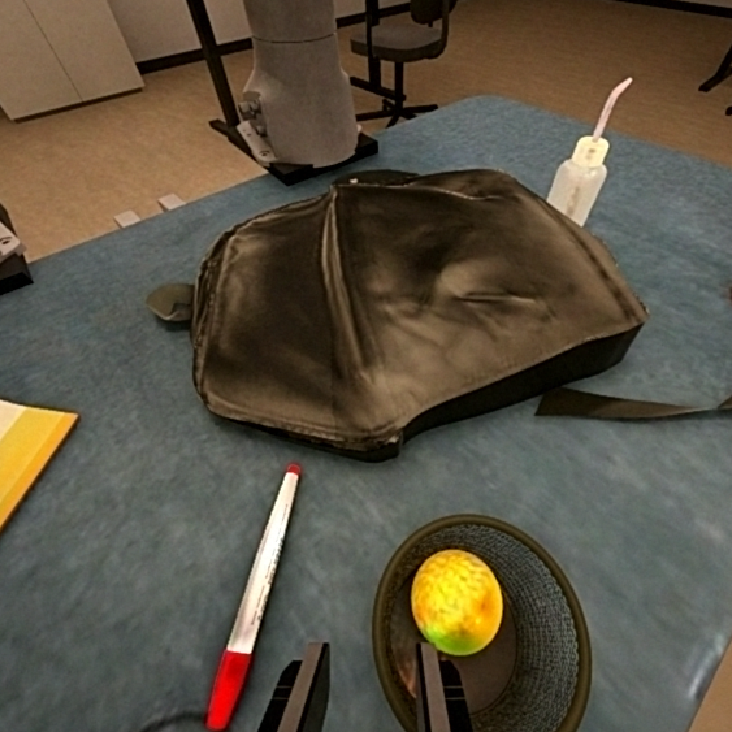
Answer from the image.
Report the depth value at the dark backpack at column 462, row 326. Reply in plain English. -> 29.2 centimetres from the camera.
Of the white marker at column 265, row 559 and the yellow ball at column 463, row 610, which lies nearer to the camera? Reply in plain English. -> The nearer one is the yellow ball.
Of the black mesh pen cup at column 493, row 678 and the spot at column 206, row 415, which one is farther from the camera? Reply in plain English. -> The spot at column 206, row 415, I'd say.
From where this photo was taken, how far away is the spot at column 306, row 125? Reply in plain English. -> 53.0 centimetres, roughly.
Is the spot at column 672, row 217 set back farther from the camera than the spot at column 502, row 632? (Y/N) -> Y
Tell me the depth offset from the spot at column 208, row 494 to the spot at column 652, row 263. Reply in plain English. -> By about 12.6 centimetres.
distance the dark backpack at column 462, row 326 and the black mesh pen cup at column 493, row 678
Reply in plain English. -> About 22.9 centimetres.
